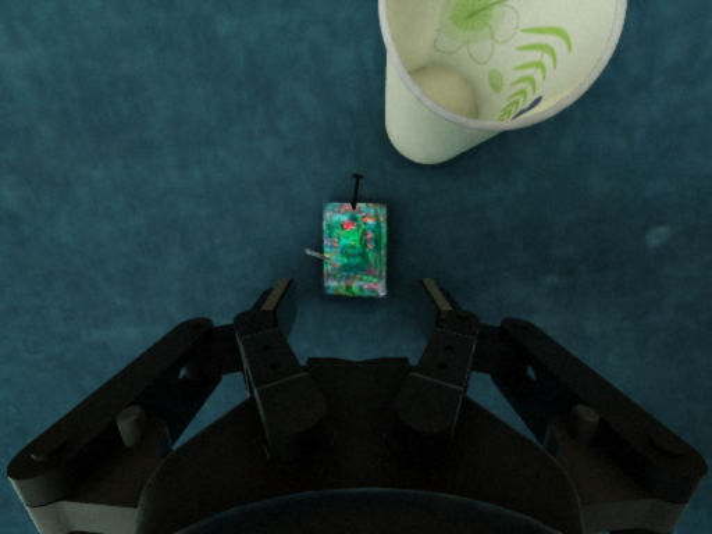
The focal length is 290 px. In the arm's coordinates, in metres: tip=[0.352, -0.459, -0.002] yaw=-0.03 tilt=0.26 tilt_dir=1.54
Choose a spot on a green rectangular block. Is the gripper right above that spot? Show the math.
Green rectangular block: at (356, 262)
Spot straight below the gripper: (355, 294)
Error right in the image ≈ -0.001 m
Error up in the image ≈ 0.017 m
Image right, in the arm's axes = (cos(yaw), sin(yaw)) = (cos(-0.03), sin(-0.03)) = (1.000, -0.030)
Image up, in the arm's axes = (-sin(yaw), cos(yaw)) = (0.030, 1.000)
Move = error right × image right + error up × image up = -0.001 × (1.000, -0.030) + 0.017 × (0.030, 1.000) = (0.000, 0.017) m
New position = tip + move = (0.352, -0.459) + (0.000, 0.017) = (0.352, -0.442) m
Length of the move = √(0.000² + 0.017²) = 0.017 m
Lined up (within 0.02 m)? 0.017 < 0.02, so yes
